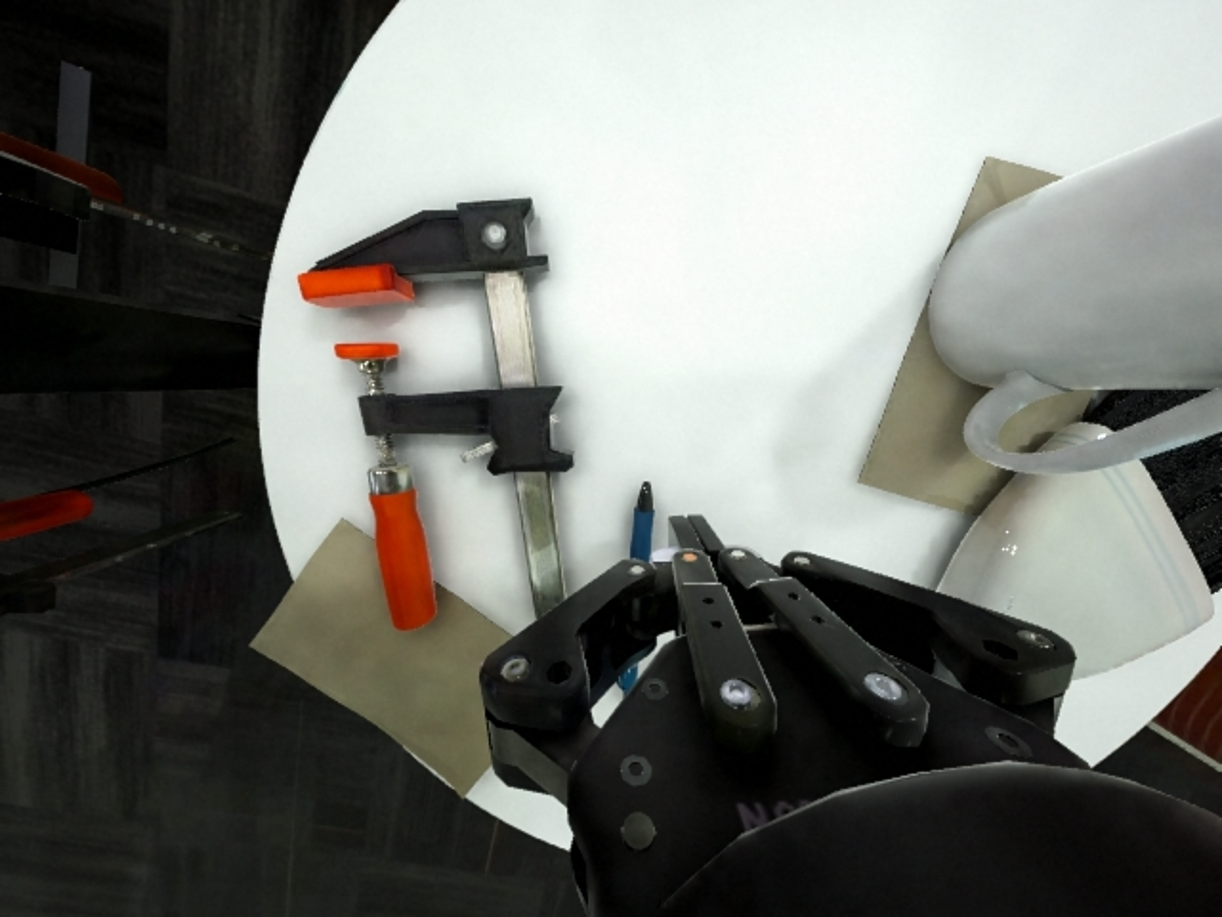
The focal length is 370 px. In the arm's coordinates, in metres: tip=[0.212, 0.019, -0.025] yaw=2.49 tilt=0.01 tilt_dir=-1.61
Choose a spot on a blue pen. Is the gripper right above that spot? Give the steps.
Blue pen: at (644, 537)
Going straight down, the gripper lands at: (668, 502)
Gap right in the picture: about -0.016 m
Gap up in the picture: about -0.016 m
Picture right, in the arm's axes = (cos(yaw), sin(yaw)) = (cos(2.49), sin(2.49)) = (-0.795, 0.606)
Picture up, in the arm's axes = (-sin(yaw), cos(yaw)) = (-0.606, -0.795)
Move = gap right * picture right + gap up * picture up = -0.016 * (-0.795, 0.606) + (-0.016) * (-0.606, -0.795) = (0.022, 0.003) m
Target = tip + move = (0.212, 0.019) + (0.022, 0.003) = (0.234, 0.022) m
Length of the move = sqrt(0.022^2 + 0.003^2) = 0.022 m
Lined up (within 0.02 m)? 0.022 >= 0.02, so no
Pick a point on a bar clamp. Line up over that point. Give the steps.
Bar clamp: at (484, 239)
Going straight down, the gripper lands at: (668, 502)
Gap right in the picture: about -0.083 m
Gap up in the picture: about 0.133 m
Picture right, in the arm's axes = (cos(yaw), sin(yaw)) = (cos(2.49), sin(2.49)) = (-0.795, 0.606)
Picture up, in the arm's axes = (-sin(yaw), cos(yaw)) = (-0.606, -0.795)
Move = gap right * picture right + gap up * picture up = -0.083 * (-0.795, 0.606) + 0.133 * (-0.606, -0.795) = (-0.015, -0.156) m
Target = tip + move = (0.212, 0.019) + (-0.015, -0.156) = (0.197, -0.137) m
Length of the move = sqrt((-0.015)^2 + (-0.156)^2) = 0.157 m
Already lined up (within 0.02 m)? 0.157 >= 0.02, so no
